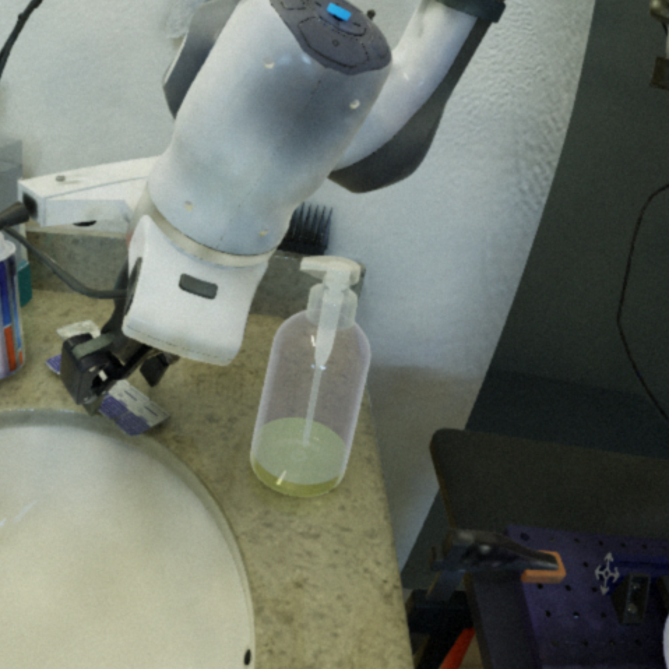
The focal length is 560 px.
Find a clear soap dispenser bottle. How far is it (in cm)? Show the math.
Position in the image: (299, 435)
Edge pixels: (261, 394), (357, 415)
Span in the image = √((357 − 261)² + (415 − 394)²) = 98 px
Real span ≈ 7.1 cm
Distance = focal length × real span / span in the image = 560 × 7.1 / 98 = 40.6 cm
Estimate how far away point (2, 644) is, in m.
0.41
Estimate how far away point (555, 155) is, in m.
0.55
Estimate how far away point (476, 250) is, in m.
0.63
